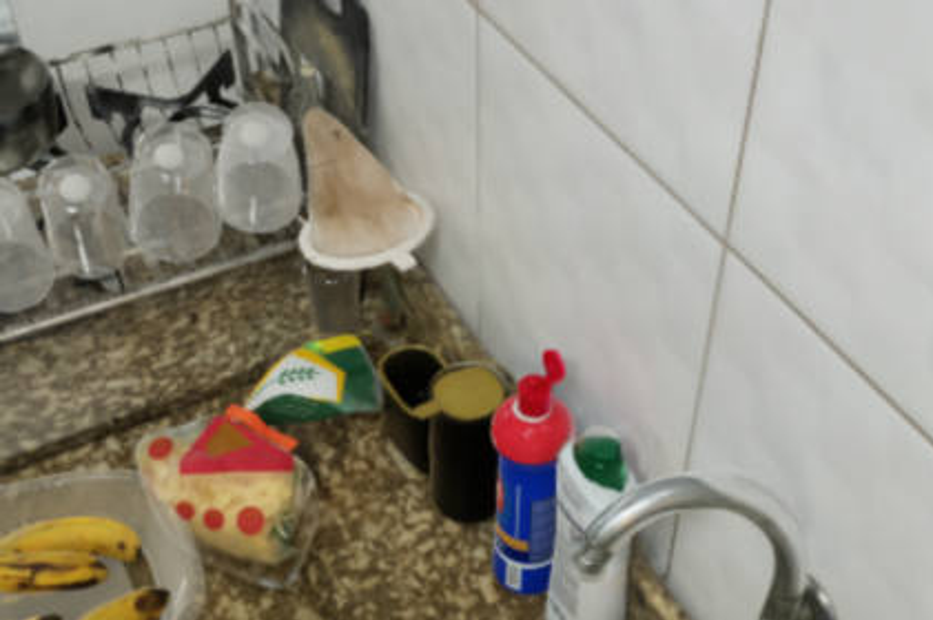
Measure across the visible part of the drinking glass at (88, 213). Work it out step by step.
True span ≈ 6.7 cm
Opposite edges: (44, 225), (119, 206)
Apparent span = sqrt((119 - 44)^2 + (225 - 206)^2) = 77 px
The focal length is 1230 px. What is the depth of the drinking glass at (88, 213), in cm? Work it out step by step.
Distance from the camera = focal length * true span / apparent span = 1230 * 6.7 / 77 = 107.0 cm
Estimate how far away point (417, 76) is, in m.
1.146
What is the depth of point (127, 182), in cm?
149.2
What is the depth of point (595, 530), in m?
0.692
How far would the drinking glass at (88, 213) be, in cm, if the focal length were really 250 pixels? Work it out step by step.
Distance from the camera = focal length * true span / apparent span = 250 * 6.7 / 77 = 21.8 cm
